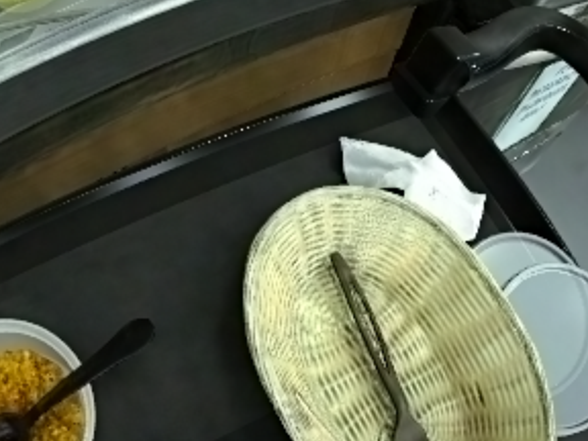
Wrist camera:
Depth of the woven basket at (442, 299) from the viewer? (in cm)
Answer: 33.8 cm
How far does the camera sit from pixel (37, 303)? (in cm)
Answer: 32.3 cm
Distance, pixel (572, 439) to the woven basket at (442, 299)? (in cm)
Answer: 15.0 cm
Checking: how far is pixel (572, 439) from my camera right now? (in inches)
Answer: 13.1 in
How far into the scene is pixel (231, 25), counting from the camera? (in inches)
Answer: 16.5 in
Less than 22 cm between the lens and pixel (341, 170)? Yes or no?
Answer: no
